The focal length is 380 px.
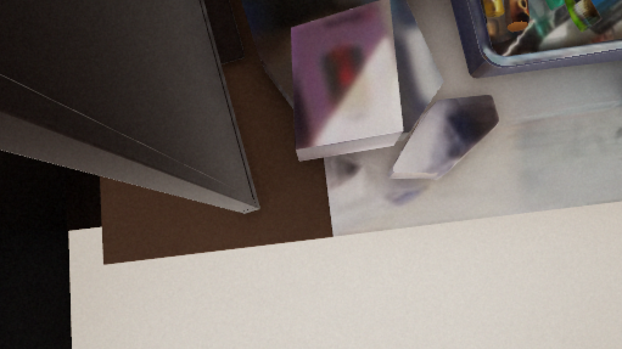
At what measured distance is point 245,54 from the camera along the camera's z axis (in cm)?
41.2

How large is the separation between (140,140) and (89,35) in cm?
3.7

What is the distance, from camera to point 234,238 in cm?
38.1

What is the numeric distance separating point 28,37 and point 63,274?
4.223 feet

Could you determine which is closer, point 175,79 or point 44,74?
point 44,74

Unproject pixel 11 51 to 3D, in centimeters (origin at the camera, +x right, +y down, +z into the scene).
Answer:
(-6.7, -2.8, 8.9)

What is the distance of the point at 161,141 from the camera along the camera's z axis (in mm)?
163

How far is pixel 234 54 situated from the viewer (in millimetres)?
403

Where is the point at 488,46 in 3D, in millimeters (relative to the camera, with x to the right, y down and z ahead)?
(156, -112, 332)

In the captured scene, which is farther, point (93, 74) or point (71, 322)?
point (71, 322)

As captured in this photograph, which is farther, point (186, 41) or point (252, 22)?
point (252, 22)

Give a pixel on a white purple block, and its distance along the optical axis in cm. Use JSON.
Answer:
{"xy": [470, 119], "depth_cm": 36.5}

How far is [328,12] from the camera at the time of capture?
0.380 metres

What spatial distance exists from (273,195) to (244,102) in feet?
0.335

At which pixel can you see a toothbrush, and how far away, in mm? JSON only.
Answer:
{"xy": [582, 15], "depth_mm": 373}

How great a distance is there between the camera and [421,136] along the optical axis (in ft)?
1.197

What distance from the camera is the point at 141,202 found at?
39.2 cm

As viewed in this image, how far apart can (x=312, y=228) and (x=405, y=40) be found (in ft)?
0.671

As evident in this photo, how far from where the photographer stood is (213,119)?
0.277m
